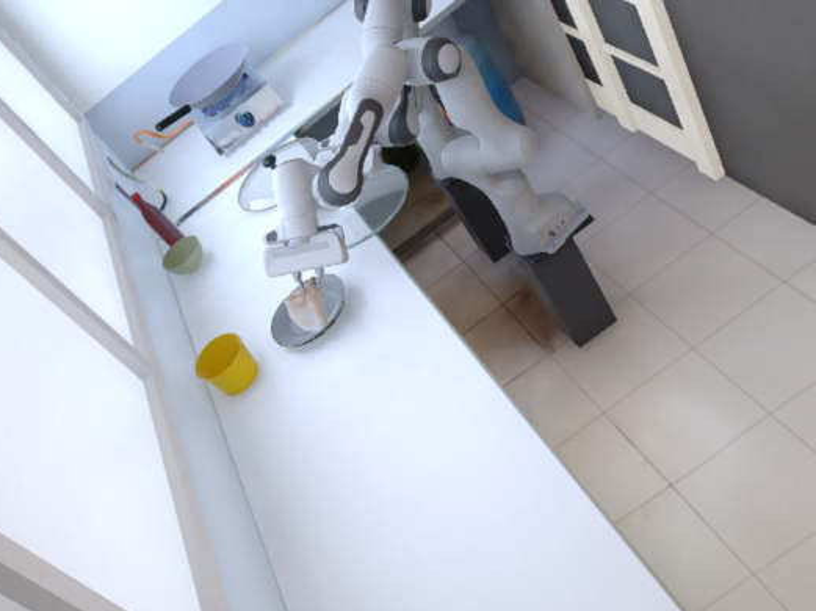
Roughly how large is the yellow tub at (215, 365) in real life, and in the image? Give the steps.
True span ≈ 15.9 cm
Opposite edges: (205, 347), (255, 380)
Apparent span = √((255 - 205)² + (380 - 347)²) = 60 px
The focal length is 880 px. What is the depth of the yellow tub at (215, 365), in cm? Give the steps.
Distance = focal length × true span / apparent span = 880 × 15.9 / 60 = 233.2 cm
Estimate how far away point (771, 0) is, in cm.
194.7
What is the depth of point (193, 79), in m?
3.215
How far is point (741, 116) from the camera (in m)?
2.428
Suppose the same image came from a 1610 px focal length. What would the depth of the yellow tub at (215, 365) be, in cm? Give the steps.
Distance = focal length × true span / apparent span = 1610 × 15.9 / 60 = 426.6 cm
